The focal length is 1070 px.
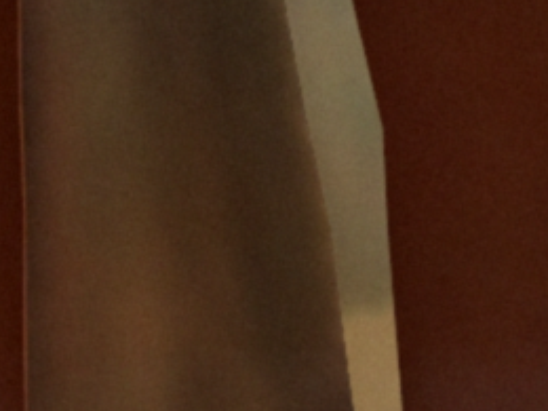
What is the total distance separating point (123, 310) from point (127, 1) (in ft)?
0.070

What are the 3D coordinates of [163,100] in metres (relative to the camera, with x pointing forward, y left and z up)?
(0.075, 0.008, 0.007)

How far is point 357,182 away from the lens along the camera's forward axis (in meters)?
0.084

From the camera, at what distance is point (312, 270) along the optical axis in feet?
0.254

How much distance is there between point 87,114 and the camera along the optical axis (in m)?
0.073

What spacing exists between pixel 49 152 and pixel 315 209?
0.019 meters

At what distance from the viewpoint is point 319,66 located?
0.084 meters

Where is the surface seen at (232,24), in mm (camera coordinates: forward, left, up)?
(77, 3, 13)

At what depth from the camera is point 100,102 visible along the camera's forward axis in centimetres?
7.3

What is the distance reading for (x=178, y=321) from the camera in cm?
7.4

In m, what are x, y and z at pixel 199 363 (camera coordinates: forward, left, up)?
(0.074, 0.005, -0.011)

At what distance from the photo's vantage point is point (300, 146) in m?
0.078

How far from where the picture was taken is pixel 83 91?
73mm

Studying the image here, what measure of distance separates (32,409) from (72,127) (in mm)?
19

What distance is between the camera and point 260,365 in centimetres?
7.5
